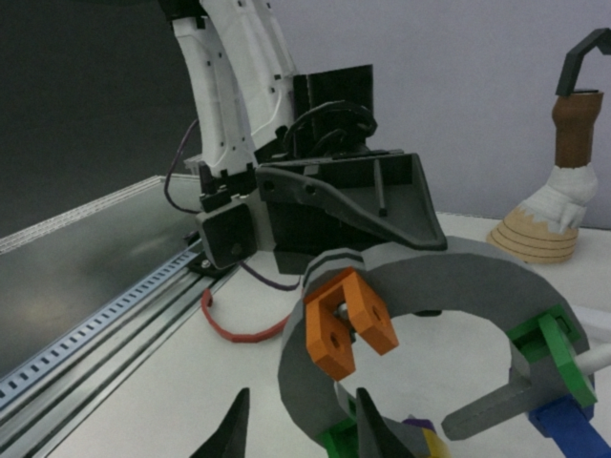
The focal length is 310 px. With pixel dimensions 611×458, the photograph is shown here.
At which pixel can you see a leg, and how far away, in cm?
(528, 232), 46.2 cm

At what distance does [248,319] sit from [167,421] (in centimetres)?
14.1

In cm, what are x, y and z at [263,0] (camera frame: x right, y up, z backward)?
(-4.4, 23.6, -31.7)

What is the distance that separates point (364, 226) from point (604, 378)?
33.4 centimetres

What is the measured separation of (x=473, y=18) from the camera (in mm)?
521

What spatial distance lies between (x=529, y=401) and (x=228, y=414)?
0.149 metres

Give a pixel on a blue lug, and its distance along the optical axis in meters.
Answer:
(574,432), 0.145 meters

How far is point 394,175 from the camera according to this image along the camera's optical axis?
18.5cm

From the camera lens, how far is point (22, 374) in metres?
0.361

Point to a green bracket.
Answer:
(587, 361)

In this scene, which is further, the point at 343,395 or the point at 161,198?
the point at 161,198

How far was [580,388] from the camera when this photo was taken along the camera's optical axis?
113 millimetres

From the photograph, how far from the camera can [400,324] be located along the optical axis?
377mm

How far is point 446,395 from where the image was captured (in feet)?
0.969

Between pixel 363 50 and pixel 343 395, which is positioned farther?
pixel 363 50

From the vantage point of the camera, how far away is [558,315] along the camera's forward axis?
13.4 cm

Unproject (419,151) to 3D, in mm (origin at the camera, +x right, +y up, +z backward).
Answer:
(243, 166, -655)

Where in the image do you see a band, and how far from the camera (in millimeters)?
(205, 299), 413 millimeters

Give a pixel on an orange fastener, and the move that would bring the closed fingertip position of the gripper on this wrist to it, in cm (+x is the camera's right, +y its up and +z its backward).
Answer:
[376,326], offset (2.6, 5.3, 3.8)

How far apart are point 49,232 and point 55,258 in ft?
0.646

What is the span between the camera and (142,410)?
1.000ft

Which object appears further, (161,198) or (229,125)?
(161,198)
